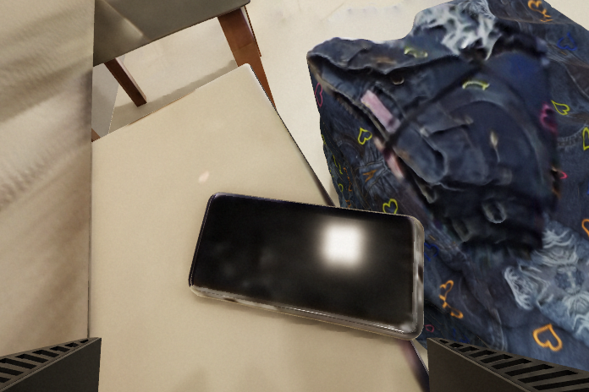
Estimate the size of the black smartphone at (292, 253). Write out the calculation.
True size ≈ 15.5 cm
Endpoints: (198, 233), (423, 281)
Size in the image = √((423 − 198)² + (281 − 233)²) = 230 px
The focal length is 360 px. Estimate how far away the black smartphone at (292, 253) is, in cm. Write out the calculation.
Depth = focal length × true size / size in the image = 360 × 15.5 / 230 = 24.3 cm
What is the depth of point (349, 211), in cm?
25.2
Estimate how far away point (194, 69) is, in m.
1.306
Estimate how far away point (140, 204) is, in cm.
31.3
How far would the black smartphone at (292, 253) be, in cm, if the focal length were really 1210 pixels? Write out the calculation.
Depth = focal length × true size / size in the image = 1210 × 15.5 / 230 = 81.5 cm
